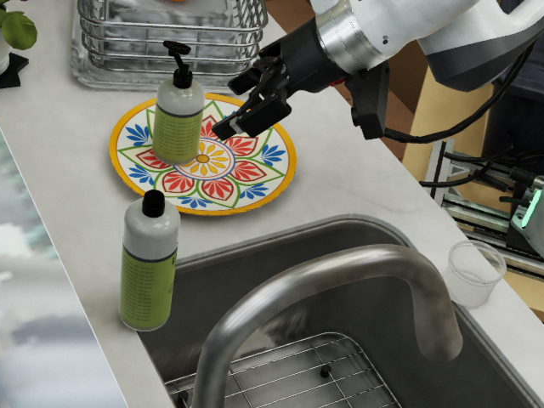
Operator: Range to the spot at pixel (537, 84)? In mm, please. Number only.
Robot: 1544
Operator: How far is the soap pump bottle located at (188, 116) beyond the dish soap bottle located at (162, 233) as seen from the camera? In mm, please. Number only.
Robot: 267
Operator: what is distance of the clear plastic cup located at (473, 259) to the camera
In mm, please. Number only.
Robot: 1191
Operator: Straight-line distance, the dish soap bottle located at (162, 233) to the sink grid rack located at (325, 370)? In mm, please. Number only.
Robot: 501
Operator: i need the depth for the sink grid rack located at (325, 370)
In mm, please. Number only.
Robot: 1347
